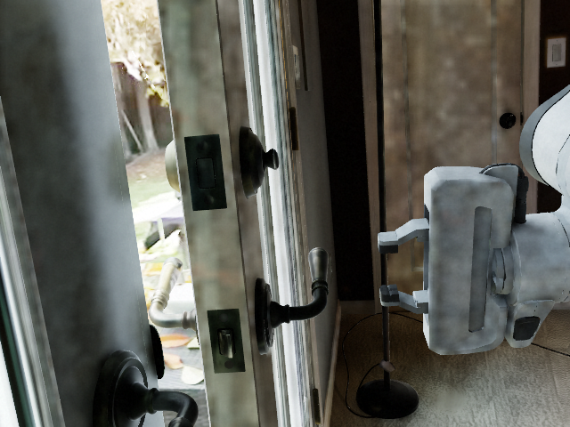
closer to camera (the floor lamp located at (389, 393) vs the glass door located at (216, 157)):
The glass door.
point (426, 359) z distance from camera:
2.14 m.
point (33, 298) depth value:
0.29 m.
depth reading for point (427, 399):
1.87 m.
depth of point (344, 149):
2.46 m.
